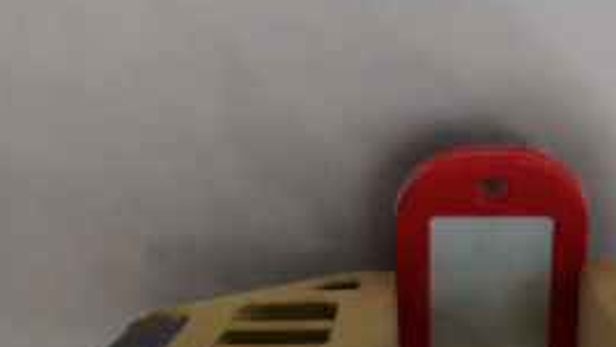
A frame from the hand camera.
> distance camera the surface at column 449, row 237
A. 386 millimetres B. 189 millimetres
B.
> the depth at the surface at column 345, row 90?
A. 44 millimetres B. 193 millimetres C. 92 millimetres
B.
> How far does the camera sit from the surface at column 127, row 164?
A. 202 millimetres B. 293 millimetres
A.
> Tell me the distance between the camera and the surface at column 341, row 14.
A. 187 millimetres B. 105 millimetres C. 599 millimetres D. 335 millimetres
A.
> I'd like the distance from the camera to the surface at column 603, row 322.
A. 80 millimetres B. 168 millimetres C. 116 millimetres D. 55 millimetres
B.
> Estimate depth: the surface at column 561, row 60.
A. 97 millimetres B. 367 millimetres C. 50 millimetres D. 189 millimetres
D.
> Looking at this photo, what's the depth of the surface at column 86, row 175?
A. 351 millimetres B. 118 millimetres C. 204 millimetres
C.
